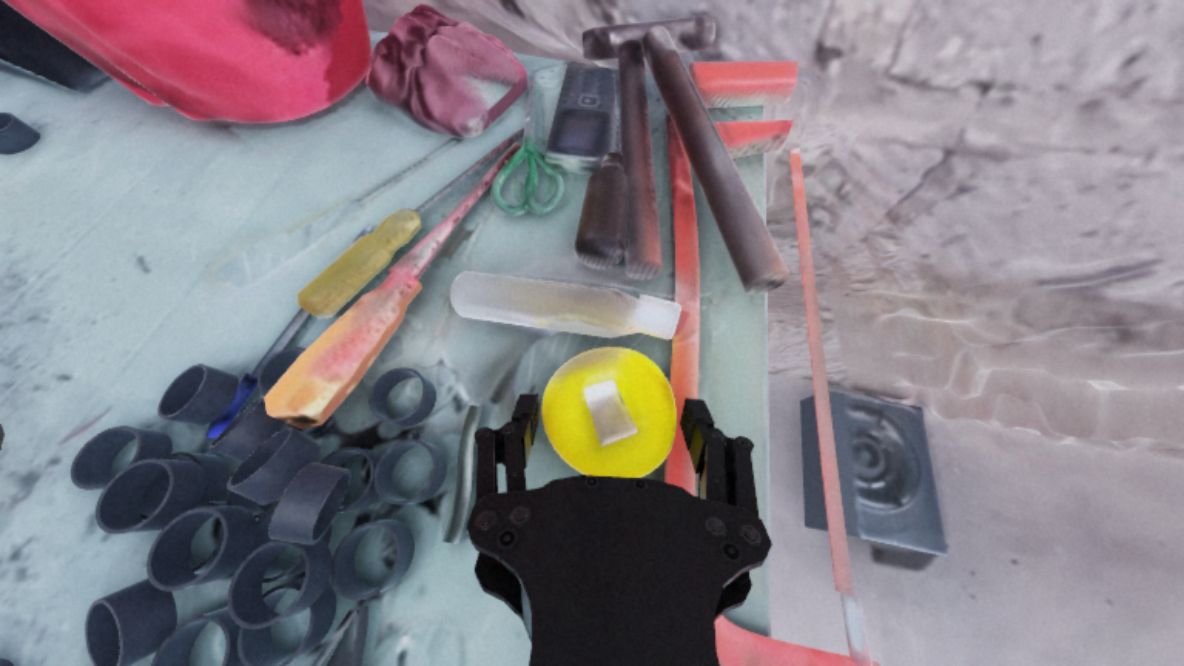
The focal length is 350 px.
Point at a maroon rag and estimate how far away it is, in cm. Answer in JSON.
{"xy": [424, 82], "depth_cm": 27.2}
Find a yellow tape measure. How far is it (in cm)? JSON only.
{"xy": [586, 427], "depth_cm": 16.2}
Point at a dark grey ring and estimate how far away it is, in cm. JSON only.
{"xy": [259, 484], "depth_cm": 14.2}
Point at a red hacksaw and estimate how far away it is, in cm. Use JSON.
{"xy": [750, 649], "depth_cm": 14.7}
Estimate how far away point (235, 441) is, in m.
0.162
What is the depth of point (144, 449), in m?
0.173
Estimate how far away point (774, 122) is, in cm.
27.9
